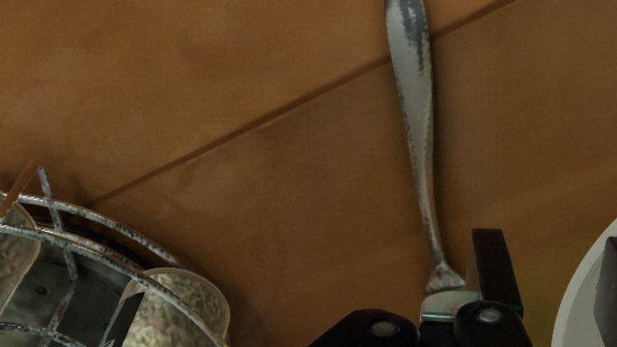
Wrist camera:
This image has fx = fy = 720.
Please say distance from gripper finger tip until the point at (350, 234).
Answer: 13 centimetres
To line the hand up with the silver fork, how far left or right, and how far up or down?
Answer: left by 3 centimetres, up by 3 centimetres
In this image, how far are the gripper's fingertips from the point at (447, 117)?
Answer: 10 centimetres
